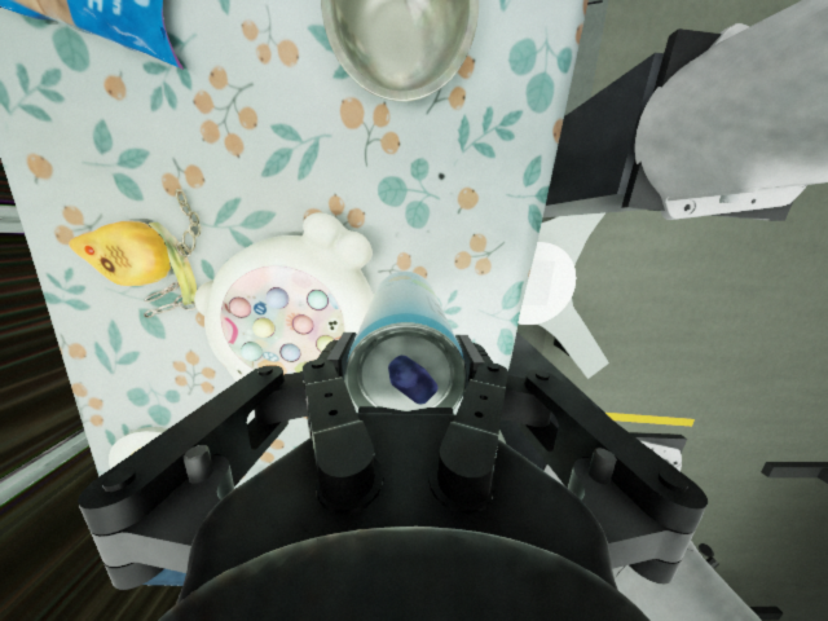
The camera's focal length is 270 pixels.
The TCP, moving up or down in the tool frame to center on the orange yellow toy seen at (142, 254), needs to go 4.0 cm up.
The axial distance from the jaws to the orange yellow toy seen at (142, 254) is 17.1 cm.
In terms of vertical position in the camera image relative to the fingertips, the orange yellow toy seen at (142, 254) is further up.
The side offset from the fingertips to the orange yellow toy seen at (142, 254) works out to 29.2 cm to the left.
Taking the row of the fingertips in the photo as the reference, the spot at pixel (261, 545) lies below it.
